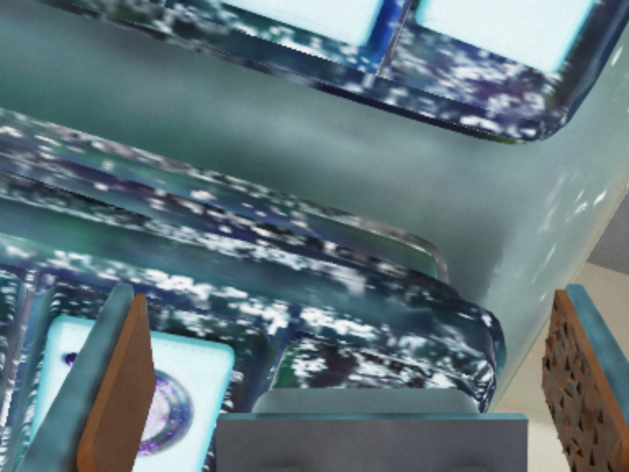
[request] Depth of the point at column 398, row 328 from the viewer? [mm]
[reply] 259 mm, roughly.
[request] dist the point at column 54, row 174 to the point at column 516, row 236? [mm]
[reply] Best guess: 177 mm.
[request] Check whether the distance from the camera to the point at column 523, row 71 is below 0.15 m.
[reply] No
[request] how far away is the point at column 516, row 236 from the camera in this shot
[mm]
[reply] Roughly 344 mm from the viewpoint.
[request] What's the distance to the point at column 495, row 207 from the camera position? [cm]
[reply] Its depth is about 33.6 cm.
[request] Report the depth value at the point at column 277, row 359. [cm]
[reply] That's 26.0 cm.
